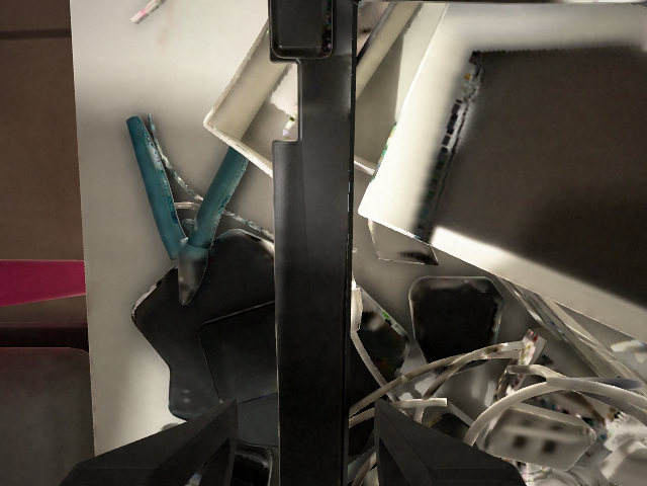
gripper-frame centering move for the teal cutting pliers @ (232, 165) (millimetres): left by 39, then up by 80
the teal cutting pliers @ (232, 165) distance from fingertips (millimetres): 126
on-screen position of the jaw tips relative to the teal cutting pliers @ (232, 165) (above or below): below
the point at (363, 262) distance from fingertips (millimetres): 95
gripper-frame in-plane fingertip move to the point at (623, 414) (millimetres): right by 132, then down by 18
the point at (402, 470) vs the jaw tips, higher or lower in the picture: lower
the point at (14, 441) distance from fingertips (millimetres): 339
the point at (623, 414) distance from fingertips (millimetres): 136
